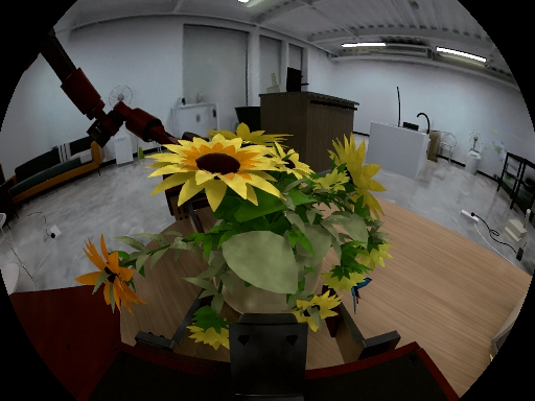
Q1. What lateral offset separates pixel [386, 274] from the gripper's fingertips? I need it in inches.
A1. 6.0 inches to the right

Q2. How far is pixel [429, 248] displaced sideways from the gripper fingers? I need it in inches.
A2. 10.6 inches to the right

Q3. Should the jaws be shifted right to match up with pixel [185, 213]?
A3. no

Q4. Tell me the along-axis distance from the gripper's tips to pixel [185, 213]. I need it in inches.
A4. approx. 4.2 inches

Q5. Measured only along the gripper's pointing direction, how far away from the fingertips is pixel [386, 274]? I need it in inches.
A5. approx. 2.0 inches

Q6. Forward distance along the tool axis, fingertips to pixel [429, 248]? I need it in inches.
A6. approx. 3.2 inches

